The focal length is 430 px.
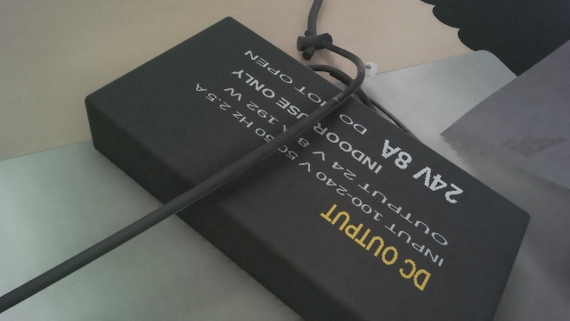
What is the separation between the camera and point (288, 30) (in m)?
0.30

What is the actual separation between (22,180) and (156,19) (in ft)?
0.48

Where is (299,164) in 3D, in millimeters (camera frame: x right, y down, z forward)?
(6, 2, 174)

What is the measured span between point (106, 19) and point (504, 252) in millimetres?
255

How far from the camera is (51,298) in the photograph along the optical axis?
0.510ft

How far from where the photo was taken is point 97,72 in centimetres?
24.3

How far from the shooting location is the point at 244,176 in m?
0.16

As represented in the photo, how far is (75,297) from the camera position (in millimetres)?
157

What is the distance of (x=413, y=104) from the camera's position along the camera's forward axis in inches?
10.43

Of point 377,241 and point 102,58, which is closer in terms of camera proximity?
point 377,241

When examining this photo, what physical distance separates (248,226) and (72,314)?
0.07m

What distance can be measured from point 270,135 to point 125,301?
85mm

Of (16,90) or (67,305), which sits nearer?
(67,305)

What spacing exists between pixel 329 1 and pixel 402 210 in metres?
0.22

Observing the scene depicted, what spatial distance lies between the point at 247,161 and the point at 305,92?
0.06 m

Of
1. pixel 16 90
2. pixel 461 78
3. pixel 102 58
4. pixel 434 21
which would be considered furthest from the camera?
pixel 434 21

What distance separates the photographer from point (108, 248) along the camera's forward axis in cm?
13.5

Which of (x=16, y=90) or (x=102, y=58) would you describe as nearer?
(x=16, y=90)

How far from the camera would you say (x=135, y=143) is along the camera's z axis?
0.543ft

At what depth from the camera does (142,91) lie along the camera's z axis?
0.586 ft

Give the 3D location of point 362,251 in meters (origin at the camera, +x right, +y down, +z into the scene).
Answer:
(0.028, 0.033, 0.156)

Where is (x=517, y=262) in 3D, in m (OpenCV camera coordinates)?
(0.113, 0.050, 0.211)

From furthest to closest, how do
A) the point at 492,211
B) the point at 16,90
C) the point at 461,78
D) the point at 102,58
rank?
the point at 461,78, the point at 102,58, the point at 16,90, the point at 492,211
